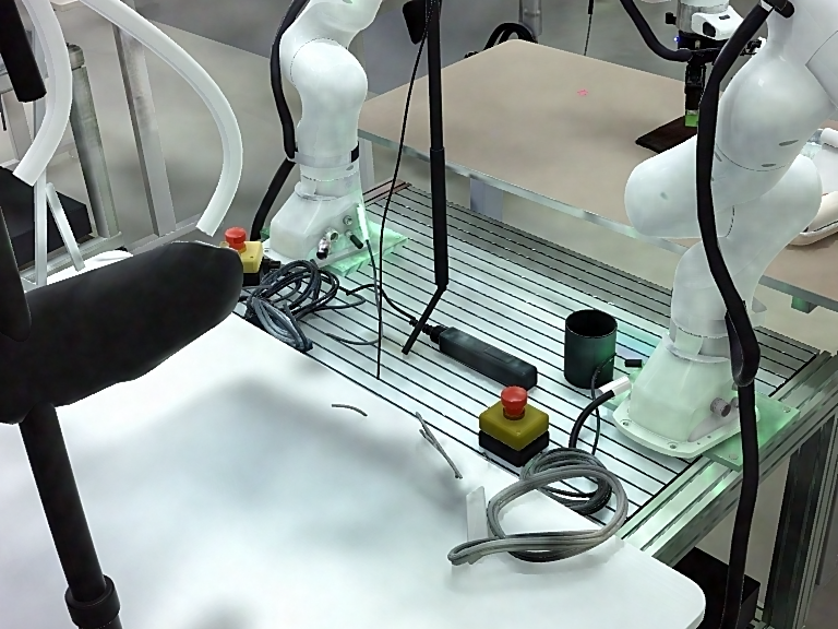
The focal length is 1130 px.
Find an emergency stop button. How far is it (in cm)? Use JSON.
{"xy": [513, 422], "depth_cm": 159.8}
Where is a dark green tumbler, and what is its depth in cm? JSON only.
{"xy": [588, 329], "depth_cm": 178.3}
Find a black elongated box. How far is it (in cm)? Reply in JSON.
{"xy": [505, 372], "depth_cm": 175.3}
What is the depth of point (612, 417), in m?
1.652
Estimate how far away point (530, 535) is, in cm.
131.9
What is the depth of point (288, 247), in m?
2.082
